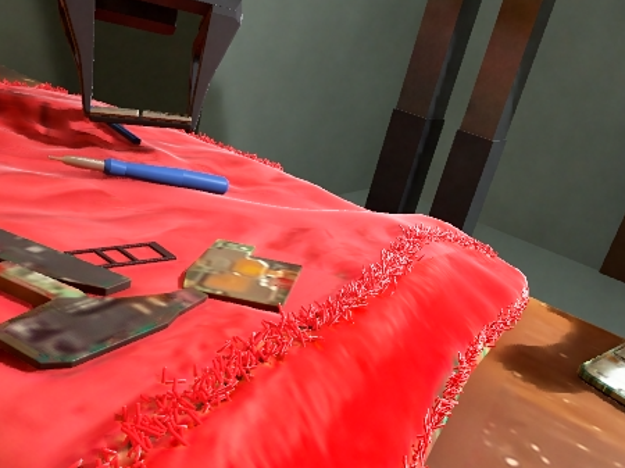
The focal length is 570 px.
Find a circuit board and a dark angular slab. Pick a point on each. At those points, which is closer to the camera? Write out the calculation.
Circuit board: pixel (240, 278), depth: about 21.9 cm
Dark angular slab: pixel (50, 338), depth: about 14.7 cm
Compare the depths: 14.7 < 21.9
Closer to the camera: dark angular slab
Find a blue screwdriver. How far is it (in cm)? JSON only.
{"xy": [181, 177], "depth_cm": 33.2}
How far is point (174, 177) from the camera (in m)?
0.330
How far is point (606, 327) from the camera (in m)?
1.958
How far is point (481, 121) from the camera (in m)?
0.724
